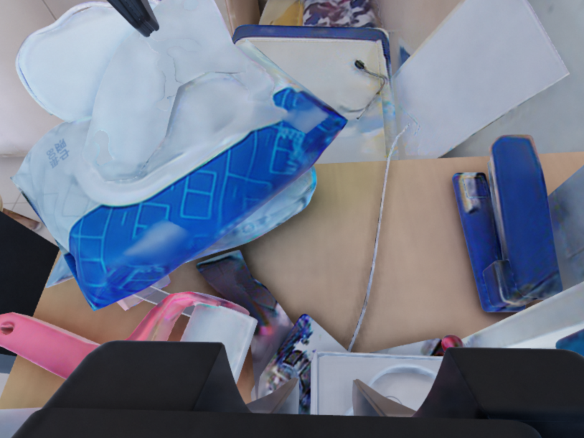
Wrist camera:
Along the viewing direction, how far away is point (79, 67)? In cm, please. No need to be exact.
about 19 centimetres

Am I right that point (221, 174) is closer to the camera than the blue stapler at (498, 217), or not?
yes

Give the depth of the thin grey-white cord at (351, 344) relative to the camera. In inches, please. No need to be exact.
about 8 inches

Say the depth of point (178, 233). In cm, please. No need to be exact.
about 17 centimetres

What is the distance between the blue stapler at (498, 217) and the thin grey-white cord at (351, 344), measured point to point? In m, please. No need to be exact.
about 0.14 metres

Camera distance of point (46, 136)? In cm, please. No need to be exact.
about 19 centimetres

